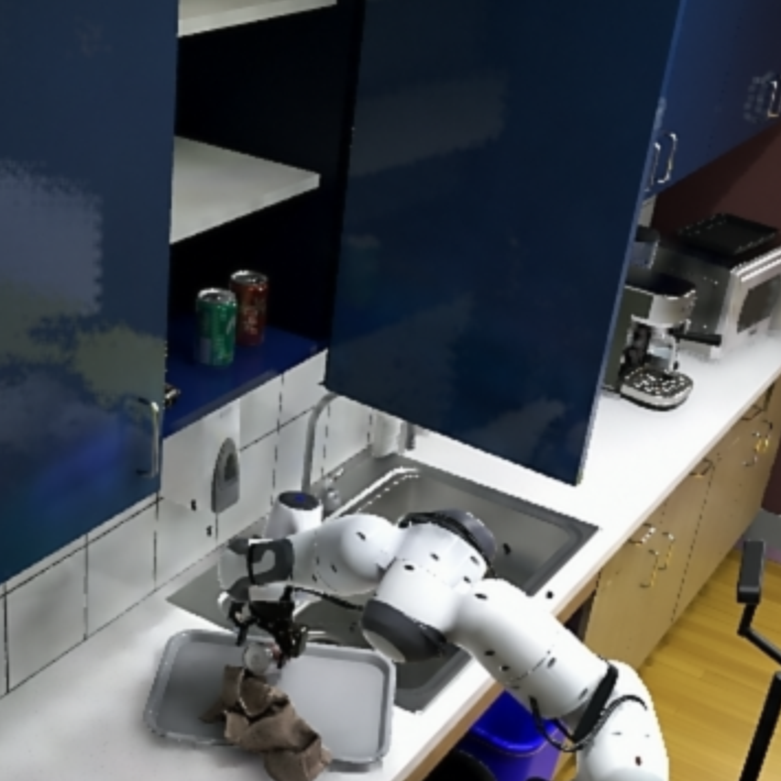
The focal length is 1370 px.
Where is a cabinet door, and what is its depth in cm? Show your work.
Position in the image: (718, 482)
Endpoints: (677, 620), (748, 425)
Size in pixels = √((748 - 677)² + (620 - 425)²) = 208 px
Physical size ≈ 60.6 cm
Distance = focal length · physical size / size in pixels = 1370 · 60.6 / 208 = 399.1 cm
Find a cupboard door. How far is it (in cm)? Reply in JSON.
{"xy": [526, 260], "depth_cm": 181.5}
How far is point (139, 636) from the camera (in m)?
2.497
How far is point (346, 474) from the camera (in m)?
3.087
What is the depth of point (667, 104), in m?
3.021
